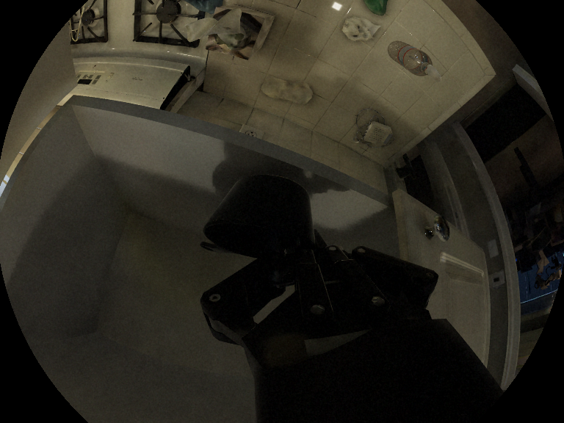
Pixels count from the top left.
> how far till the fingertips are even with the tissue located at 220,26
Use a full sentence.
Ignoring sideways offset, the tissue located at 220,26 is ahead of the fingertips along the gripper's axis by 16cm.
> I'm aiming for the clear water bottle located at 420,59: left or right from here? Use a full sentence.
To bring the tool in line with the clear water bottle located at 420,59, nudge it right.
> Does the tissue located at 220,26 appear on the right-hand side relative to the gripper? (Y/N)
N
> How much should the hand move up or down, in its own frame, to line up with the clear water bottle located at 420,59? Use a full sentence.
For the arm to point straight at the clear water bottle located at 420,59, its up/down shift in the tool frame is 29cm up.
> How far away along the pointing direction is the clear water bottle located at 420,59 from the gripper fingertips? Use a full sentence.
Along where the gripper points, the separation between its tips and the clear water bottle located at 420,59 is 14cm.
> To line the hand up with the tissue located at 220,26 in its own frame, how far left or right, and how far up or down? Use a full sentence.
The sideways and vertical offset from the gripper's axis to the tissue located at 220,26 is 12cm to the left and 32cm up.
